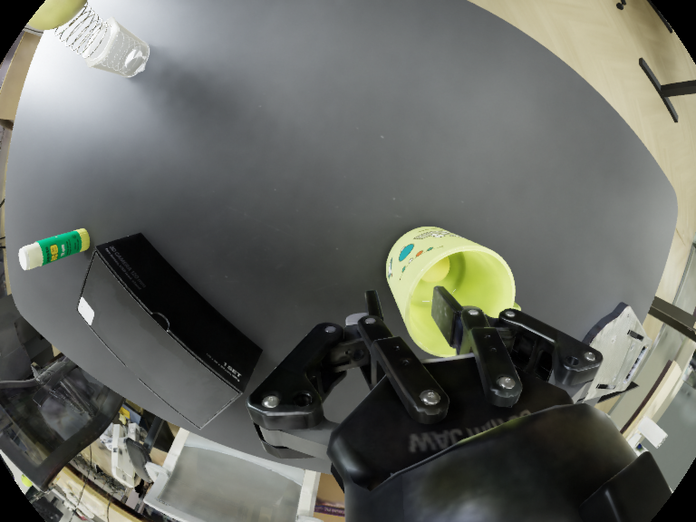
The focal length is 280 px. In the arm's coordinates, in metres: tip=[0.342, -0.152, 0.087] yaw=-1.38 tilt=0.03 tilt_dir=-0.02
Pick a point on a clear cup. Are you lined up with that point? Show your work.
Clear cup: pixel (126, 58)
Going straight down, the gripper lands at: (383, 261)
Gap right in the image ~ -0.261 m
Gap up in the image ~ 0.248 m
Image right, in the arm's axes = (cos(yaw), sin(yaw)) = (cos(-1.38), sin(-1.38)) = (0.190, -0.982)
Image up, in the arm's axes = (-sin(yaw), cos(yaw)) = (0.982, 0.190)
Move = gap right * image right + gap up * image up = -0.261 * (0.190, -0.982) + 0.248 * (0.982, 0.190) = (0.194, 0.303) m
Target = tip + move = (0.342, -0.152) + (0.194, 0.303) = (0.536, 0.151) m
Length of the move = sqrt(0.194**2 + 0.303**2) = 0.360 m
Lined up (within 0.02 m)? 0.360 >= 0.02, so no
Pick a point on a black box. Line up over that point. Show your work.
Black box: pixel (103, 314)
Going straight down, the gripper lands at: (383, 261)
Gap right in the image ~ -0.286 m
Gap up in the image ~ -0.020 m
Image right, in the arm's axes = (cos(yaw), sin(yaw)) = (cos(-1.38), sin(-1.38)) = (0.190, -0.982)
Image up, in the arm's axes = (-sin(yaw), cos(yaw)) = (0.982, 0.190)
Move = gap right * image right + gap up * image up = -0.286 * (0.190, -0.982) + (-0.020) * (0.982, 0.190) = (-0.074, 0.277) m
Target = tip + move = (0.342, -0.152) + (-0.074, 0.277) = (0.268, 0.125) m
Length of the move = sqrt((-0.074)**2 + 0.277**2) = 0.287 m
Lined up before moving (within 0.02 m)? 0.287 >= 0.02, so no
